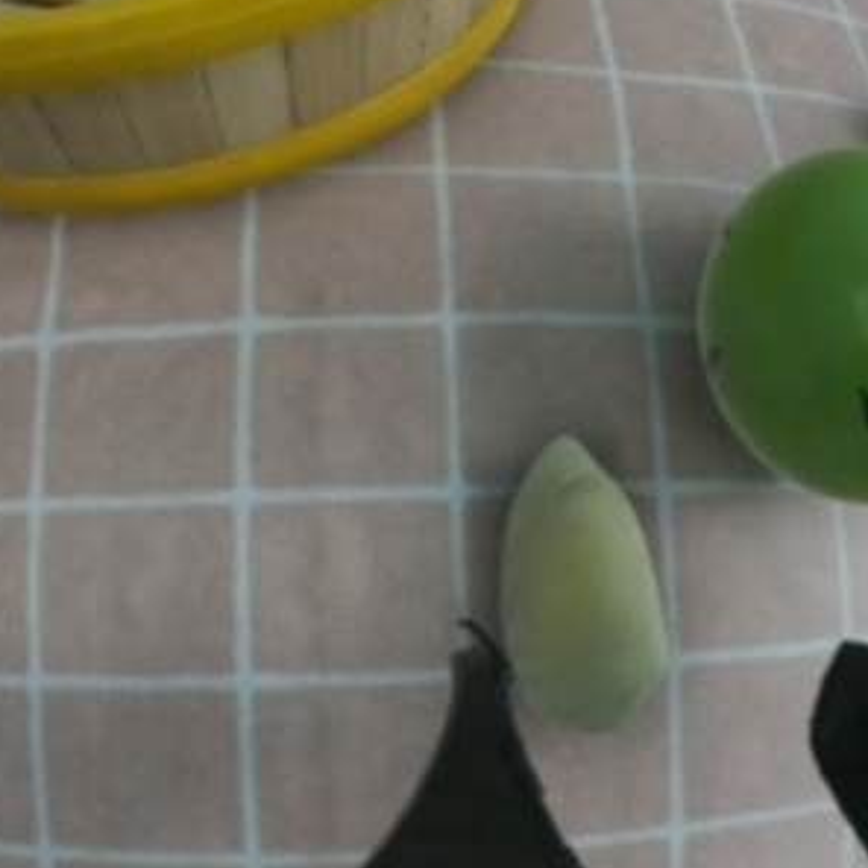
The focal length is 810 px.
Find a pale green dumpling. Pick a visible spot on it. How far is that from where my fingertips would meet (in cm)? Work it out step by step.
Where the fingertips would meet: pixel (677, 698), depth ≈ 11.7 cm
Pale green dumpling: pixel (582, 549), depth ≈ 15.1 cm
Ahead = object depth − fingertip depth = 15.1 − 11.7 = 3.4 cm
Right of the fingertips ≈ -0.8 cm
Down from the fingertips ≈ -2.2 cm
Straight-line distance = √(ahead² + right² + down²) = √(3.4² + (-0.8)² + (-2.2)²) = 4.1 cm
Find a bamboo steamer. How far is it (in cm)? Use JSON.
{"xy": [294, 98], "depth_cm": 15.9}
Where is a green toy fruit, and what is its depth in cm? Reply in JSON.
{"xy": [825, 350], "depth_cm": 12.1}
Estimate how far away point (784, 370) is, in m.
0.13
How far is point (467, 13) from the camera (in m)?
0.17
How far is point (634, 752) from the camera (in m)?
0.17
